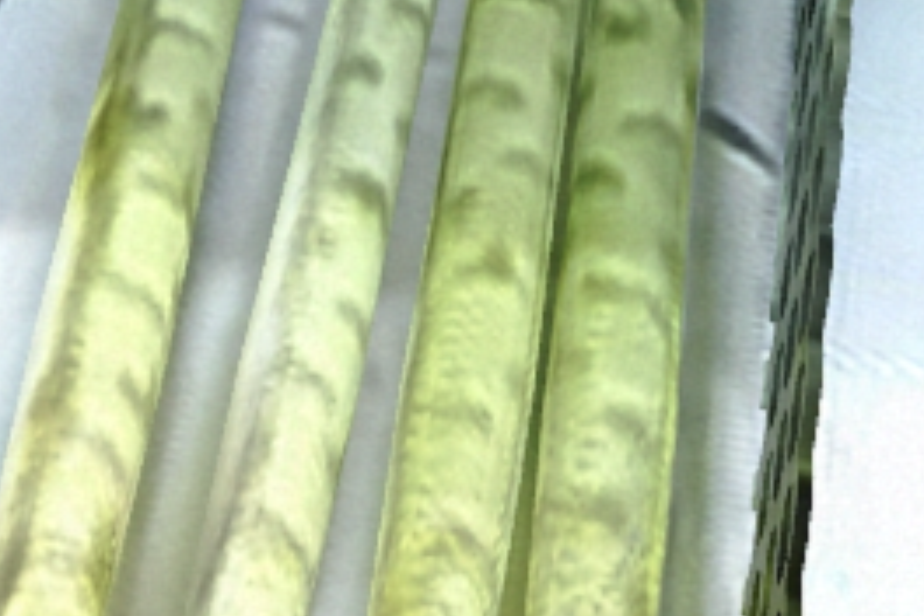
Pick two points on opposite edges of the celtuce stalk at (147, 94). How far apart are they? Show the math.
Physical size: about 4.0 cm
Edges: (98, 81), (216, 112)
Apparent size = sqrt((216 - 98)^2 + (112 - 81)^2) = 122 px
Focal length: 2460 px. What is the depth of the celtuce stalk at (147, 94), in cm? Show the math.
Depth = focal length * physical size / apparent size = 2460 * 4.0 / 122 = 80.7 cm
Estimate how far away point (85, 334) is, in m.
0.748
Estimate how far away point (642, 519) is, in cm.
74.6
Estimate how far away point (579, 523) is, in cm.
74.2
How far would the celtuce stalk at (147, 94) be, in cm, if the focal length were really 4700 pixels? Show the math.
Depth = focal length * physical size / apparent size = 4700 * 4.0 / 122 = 154.1 cm
